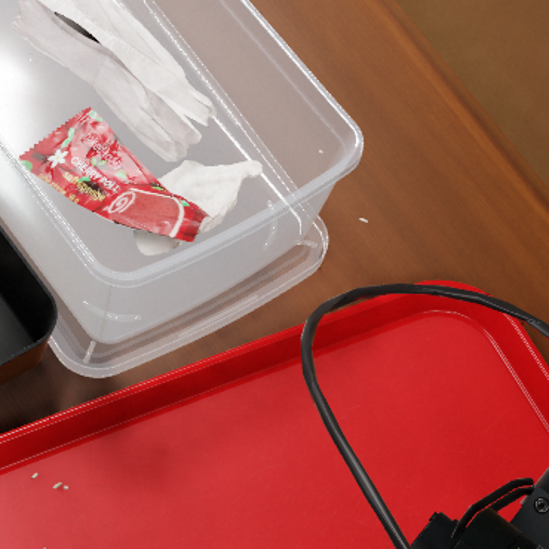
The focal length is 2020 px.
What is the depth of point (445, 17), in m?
1.319
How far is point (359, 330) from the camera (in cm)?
121.0
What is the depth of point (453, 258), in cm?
125.4
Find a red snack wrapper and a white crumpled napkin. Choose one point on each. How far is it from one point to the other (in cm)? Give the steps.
Red snack wrapper: pixel (85, 147), depth: about 124.9 cm
White crumpled napkin: pixel (104, 33), depth: about 125.6 cm
Difference in the image plane: about 7.2 cm
Depth difference = 125.6 - 124.9 = 0.7 cm
Total distance = sqrt(difference in the image plane^2 + depth difference^2) = sqrt(7.2^2 + 0.7^2) = 7.2 cm
